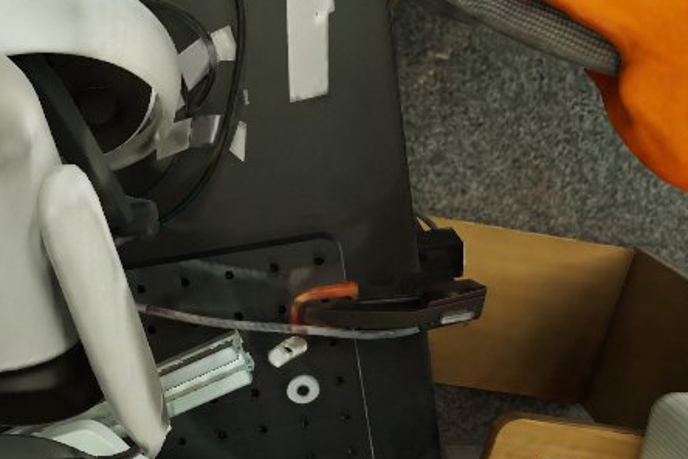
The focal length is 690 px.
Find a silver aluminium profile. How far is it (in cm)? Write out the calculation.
Position in the image: (233, 366)
Opposite edges: (193, 347), (215, 398)
Span in pixels = sqrt((215 - 193)**2 + (398 - 347)**2) = 56 px
Actual span ~ 3.2 cm
Depth = focal length * actual span / span in pixels = 690 * 3.2 / 56 = 39.4 cm
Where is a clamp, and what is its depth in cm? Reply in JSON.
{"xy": [431, 307], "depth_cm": 36.0}
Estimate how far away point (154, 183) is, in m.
0.371
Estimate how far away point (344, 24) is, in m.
0.350
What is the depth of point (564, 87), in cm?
111.4
